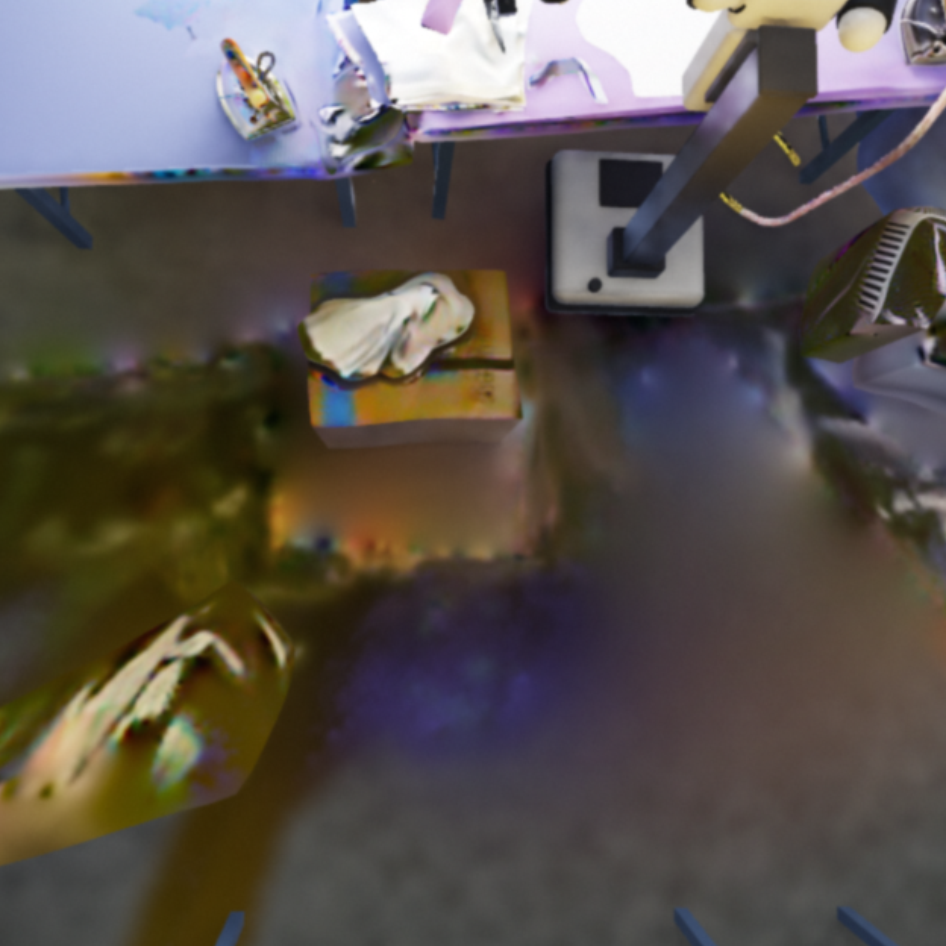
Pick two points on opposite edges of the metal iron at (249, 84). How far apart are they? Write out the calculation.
Actual span ≈ 13.6 cm
Edges: (219, 95), (275, 76)
Span in pixels = sqrt((275 - 219)^2 + (95 - 76)^2) = 59 px
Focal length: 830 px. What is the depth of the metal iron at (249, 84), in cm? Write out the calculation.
Depth = focal length * actual span / span in pixels = 830 * 13.6 / 59 = 191.3 cm
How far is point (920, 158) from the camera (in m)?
2.574
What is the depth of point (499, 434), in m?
2.433
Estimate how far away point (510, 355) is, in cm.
215.1
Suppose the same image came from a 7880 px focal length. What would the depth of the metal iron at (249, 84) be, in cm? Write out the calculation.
Depth = focal length * actual span / span in pixels = 7880 * 13.6 / 59 = 1816.4 cm
